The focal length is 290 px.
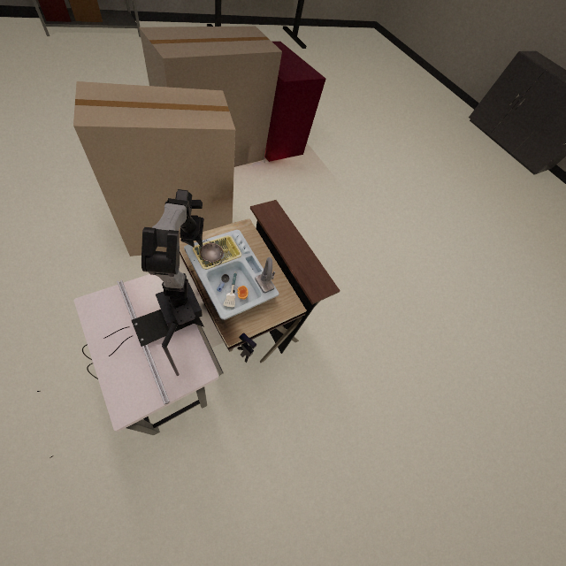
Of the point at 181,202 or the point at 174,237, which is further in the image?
the point at 181,202

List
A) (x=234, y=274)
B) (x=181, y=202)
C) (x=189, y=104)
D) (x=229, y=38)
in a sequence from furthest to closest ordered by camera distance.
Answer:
(x=229, y=38) > (x=189, y=104) > (x=234, y=274) > (x=181, y=202)

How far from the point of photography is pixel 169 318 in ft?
3.679

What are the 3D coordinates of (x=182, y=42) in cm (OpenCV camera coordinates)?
(-67.2, -161.4, 191.9)

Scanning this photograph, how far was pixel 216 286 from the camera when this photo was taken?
1258 mm

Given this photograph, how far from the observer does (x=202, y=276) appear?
3.934 feet

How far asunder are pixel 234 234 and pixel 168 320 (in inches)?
18.81

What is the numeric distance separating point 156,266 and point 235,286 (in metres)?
0.510

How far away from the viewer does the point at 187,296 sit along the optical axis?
1.183 m

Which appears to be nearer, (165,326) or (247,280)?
(165,326)

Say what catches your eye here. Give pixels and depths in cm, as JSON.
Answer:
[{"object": "light blue sink", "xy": [248, 263], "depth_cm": 127.8}, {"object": "yellow dish drainer", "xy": [233, 249], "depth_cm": 128.9}, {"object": "metal colander", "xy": [215, 254], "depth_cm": 128.9}]

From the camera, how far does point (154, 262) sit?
0.786m

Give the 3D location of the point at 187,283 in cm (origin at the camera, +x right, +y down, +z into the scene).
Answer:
(-35.7, 0.2, 106.6)

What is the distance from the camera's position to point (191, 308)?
44.99 inches

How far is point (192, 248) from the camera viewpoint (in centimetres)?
125.6

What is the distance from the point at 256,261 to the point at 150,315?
0.498m

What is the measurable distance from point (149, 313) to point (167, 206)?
493 mm

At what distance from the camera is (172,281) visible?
93.7 cm
